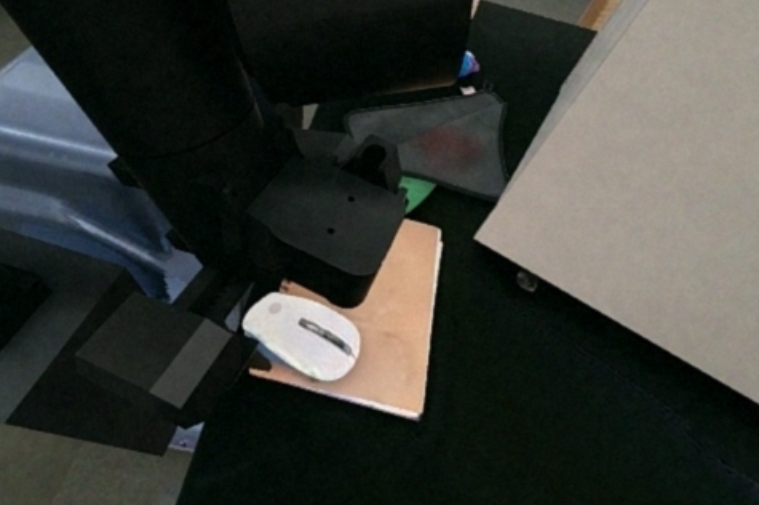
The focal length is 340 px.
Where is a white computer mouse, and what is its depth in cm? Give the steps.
Position in the image: (285, 330)
Endpoints: (246, 313), (357, 356)
Size in pixels = sqrt((357 - 246)**2 + (356 - 313)**2) = 119 px
Physical size ~ 9.7 cm
Distance from the camera = focal length * physical size / size in pixels = 340 * 9.7 / 119 = 27.7 cm
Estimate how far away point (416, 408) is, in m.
0.28
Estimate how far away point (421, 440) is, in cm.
28.0
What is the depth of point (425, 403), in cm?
29.6
